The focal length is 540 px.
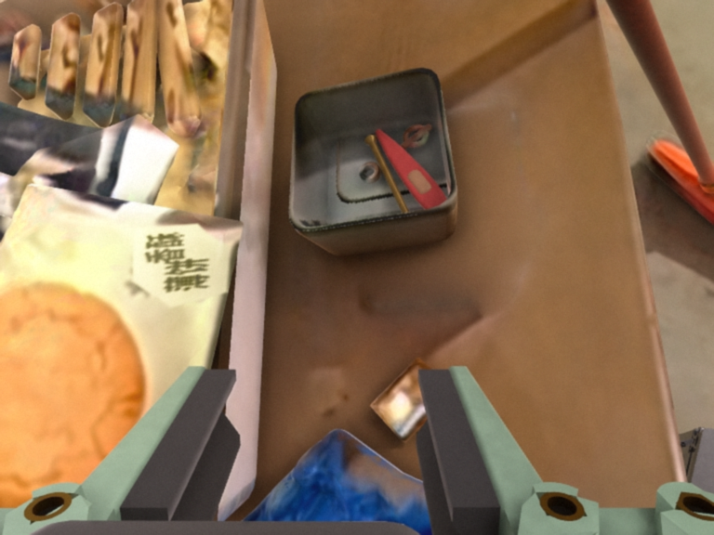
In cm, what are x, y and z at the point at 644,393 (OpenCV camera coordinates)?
(12.6, 5.5, 23.4)

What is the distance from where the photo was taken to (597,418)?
0.235 m

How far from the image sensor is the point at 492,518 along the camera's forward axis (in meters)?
0.085

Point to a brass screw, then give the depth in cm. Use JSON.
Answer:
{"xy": [385, 170], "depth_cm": 30.2}

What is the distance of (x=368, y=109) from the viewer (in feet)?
0.992

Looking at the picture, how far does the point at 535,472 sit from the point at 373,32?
12.76 inches

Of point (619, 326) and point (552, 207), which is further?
point (552, 207)

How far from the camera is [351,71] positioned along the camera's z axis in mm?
346

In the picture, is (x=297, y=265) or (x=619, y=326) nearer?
(x=619, y=326)

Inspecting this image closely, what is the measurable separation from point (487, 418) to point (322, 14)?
33.9 cm

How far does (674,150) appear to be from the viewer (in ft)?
3.139

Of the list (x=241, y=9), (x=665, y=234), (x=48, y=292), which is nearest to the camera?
(x=48, y=292)

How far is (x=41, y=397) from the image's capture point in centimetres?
17.9

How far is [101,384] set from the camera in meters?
0.181

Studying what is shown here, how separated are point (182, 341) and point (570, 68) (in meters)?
0.256

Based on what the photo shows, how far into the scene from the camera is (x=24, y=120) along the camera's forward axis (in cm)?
27.6

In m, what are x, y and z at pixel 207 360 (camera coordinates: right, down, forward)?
(-0.054, 0.034, 0.195)

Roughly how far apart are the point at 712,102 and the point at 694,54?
12.6 centimetres

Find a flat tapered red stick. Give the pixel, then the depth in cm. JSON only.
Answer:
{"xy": [412, 174], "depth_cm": 29.5}

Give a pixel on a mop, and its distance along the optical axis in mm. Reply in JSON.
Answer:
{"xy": [673, 164], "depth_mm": 956}
